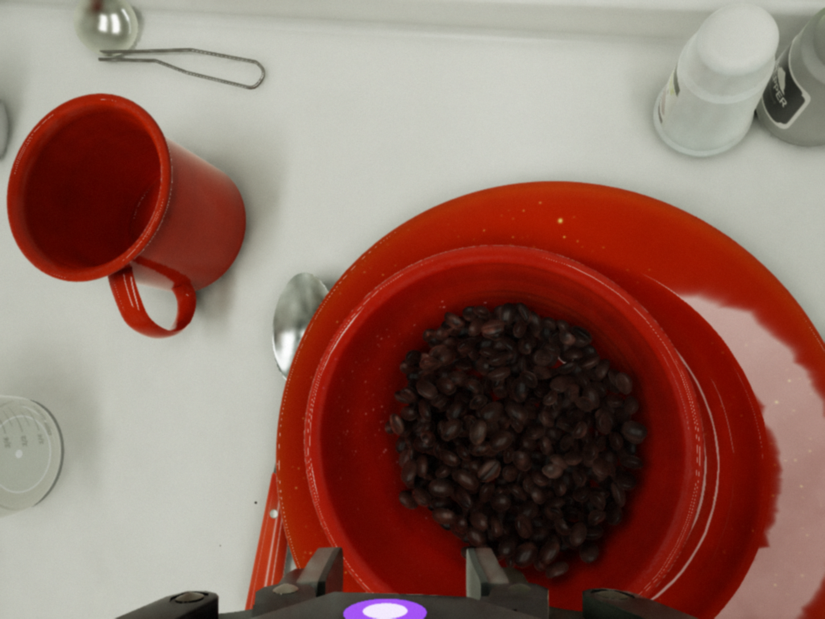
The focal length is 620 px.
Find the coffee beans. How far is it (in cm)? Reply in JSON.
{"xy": [490, 443], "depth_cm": 28.7}
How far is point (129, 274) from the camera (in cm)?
29.6
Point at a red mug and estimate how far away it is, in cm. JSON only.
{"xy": [62, 195], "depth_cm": 32.5}
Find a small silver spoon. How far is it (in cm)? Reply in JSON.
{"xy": [104, 33], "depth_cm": 39.6}
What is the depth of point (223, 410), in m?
0.349
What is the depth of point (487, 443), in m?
0.288
